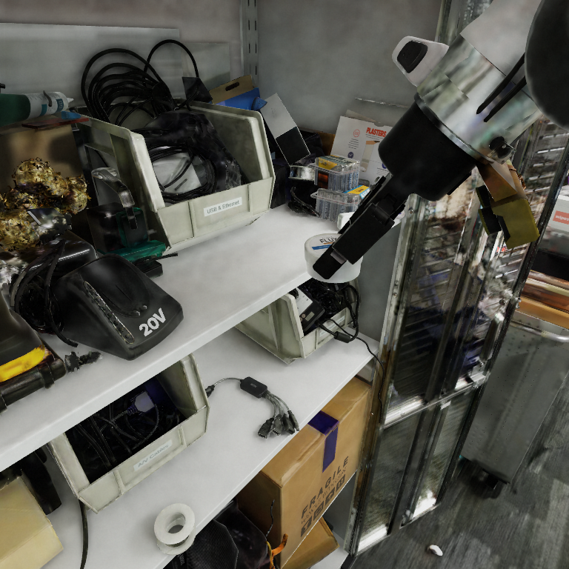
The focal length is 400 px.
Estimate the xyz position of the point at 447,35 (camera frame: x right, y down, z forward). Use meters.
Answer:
(0.231, -0.355, 0.571)

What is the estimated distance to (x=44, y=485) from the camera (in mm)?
550

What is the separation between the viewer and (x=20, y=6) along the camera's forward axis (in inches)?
20.45

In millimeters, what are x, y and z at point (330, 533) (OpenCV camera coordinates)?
(132, 720, 1161)

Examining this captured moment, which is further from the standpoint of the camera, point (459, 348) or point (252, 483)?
point (459, 348)

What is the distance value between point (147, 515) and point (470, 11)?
2.731 feet

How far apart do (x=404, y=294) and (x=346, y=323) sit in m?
0.16

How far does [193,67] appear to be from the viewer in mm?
726

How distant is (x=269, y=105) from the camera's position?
2.507ft

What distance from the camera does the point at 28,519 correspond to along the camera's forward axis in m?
0.50

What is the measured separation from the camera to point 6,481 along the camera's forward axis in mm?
525

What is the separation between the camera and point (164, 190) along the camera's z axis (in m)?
0.58

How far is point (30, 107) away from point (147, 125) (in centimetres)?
20.1

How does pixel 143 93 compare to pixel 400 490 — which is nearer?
pixel 143 93

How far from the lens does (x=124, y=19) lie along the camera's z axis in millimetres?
619

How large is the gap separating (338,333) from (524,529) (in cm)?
144.6

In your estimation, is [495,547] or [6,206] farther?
[495,547]
